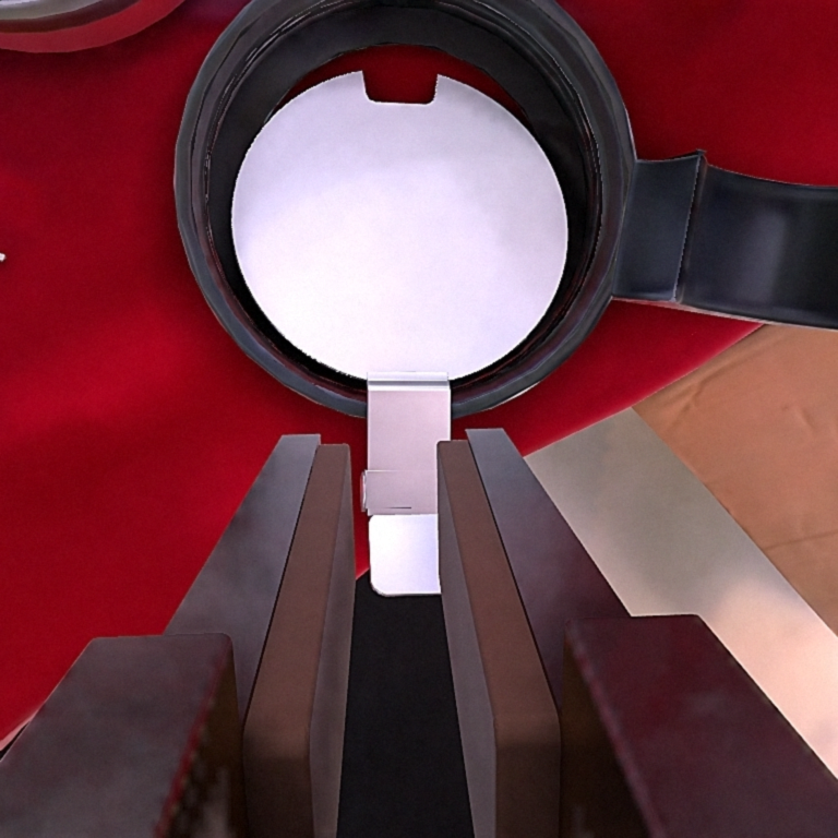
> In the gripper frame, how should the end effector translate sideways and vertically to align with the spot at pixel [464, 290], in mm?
To line the gripper up with the spot at pixel [464, 290] in its own frame, it should move 12 millimeters right and 15 millimeters up.
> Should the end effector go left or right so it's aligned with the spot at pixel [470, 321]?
To bring the tool in line with the spot at pixel [470, 321], nudge it right.
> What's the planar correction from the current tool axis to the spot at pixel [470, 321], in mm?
To center the spot at pixel [470, 321] on the tool axis, the gripper moves 13 millimeters right and 11 millimeters up.
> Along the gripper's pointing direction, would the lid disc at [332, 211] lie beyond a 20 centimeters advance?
Nope
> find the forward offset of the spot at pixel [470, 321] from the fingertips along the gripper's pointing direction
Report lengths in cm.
The remaining forward travel before the fingers are even with the spot at pixel [470, 321] is 5.7 centimeters.
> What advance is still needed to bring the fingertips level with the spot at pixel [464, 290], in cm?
Counting only the direction the gripper points, the spot at pixel [464, 290] is ahead of the jaw tips by 5.9 centimeters.
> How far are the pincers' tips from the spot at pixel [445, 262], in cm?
Distance from the claw tips to the spot at pixel [445, 262] is estimated at 6.5 centimeters.
